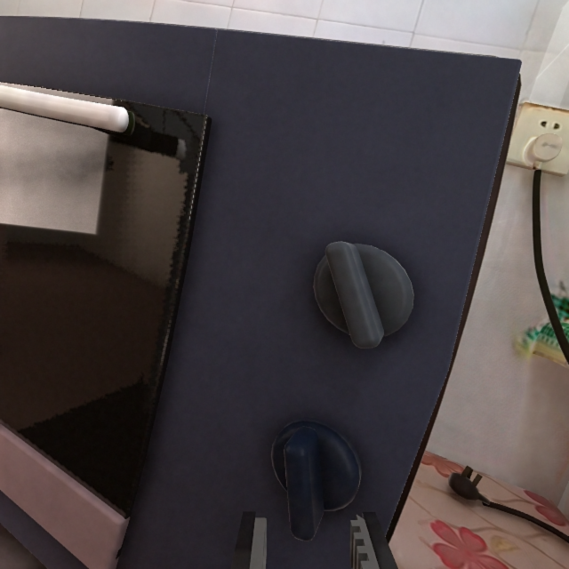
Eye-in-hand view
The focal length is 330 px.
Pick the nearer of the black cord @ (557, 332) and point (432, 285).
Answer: Point (432, 285) is nearer the lens.
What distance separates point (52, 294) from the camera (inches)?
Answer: Roughly 6.8 inches.
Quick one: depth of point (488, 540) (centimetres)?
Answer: Its depth is about 36.0 centimetres.
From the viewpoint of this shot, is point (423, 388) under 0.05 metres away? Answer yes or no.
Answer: No
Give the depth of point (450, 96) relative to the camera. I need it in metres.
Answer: That's 0.105 metres.
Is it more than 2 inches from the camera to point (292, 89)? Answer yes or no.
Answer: Yes
